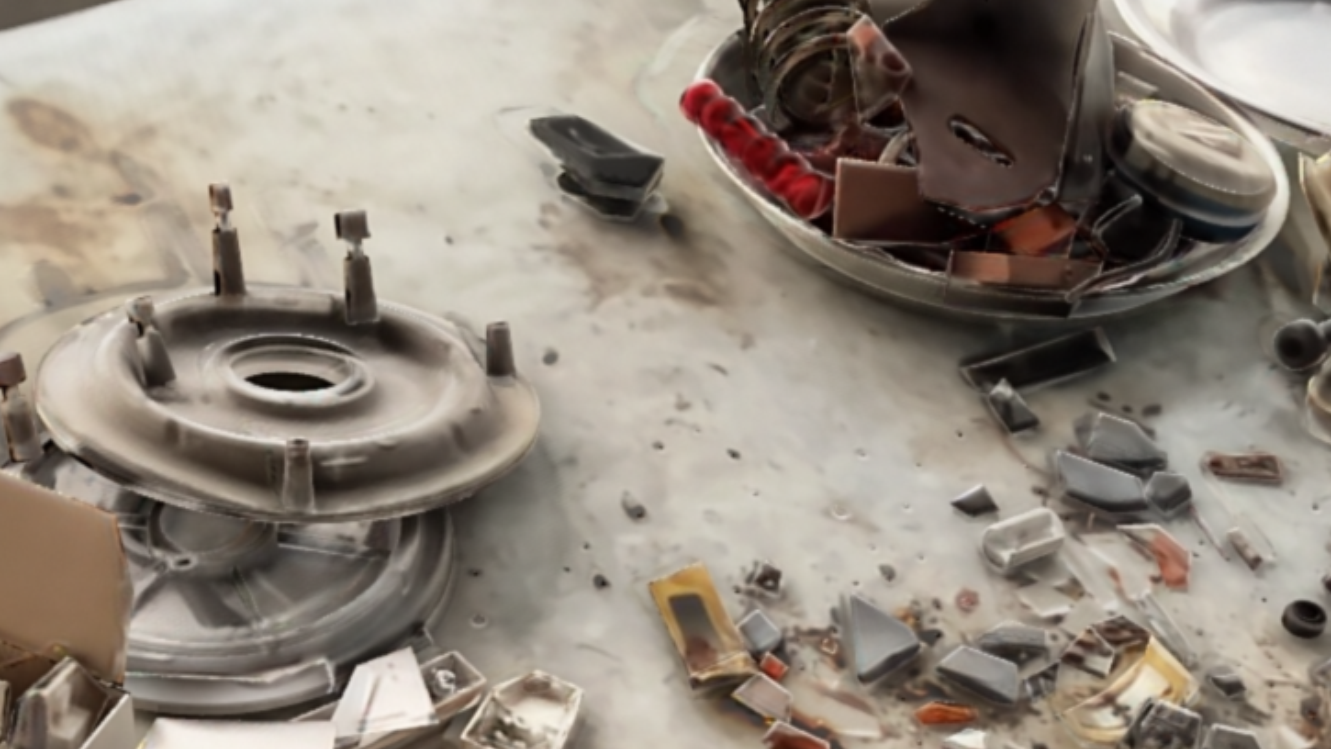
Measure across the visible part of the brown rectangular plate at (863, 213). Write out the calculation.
True size ≈ 2.9 cm
Edge pixels: (910, 243), (914, 167)
Size in pixels = √((914 − 910)² + (243 − 167)²) = 76 px
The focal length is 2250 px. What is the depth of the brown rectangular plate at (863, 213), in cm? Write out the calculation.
Distance = focal length × true size / size in pixels = 2250 × 2.9 / 76 = 85.9 cm
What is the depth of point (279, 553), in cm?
72.4
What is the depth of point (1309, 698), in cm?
71.2
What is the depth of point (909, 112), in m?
0.86
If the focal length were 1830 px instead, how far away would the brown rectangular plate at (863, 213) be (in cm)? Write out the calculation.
Distance = focal length × true size / size in pixels = 1830 × 2.9 / 76 = 69.8 cm
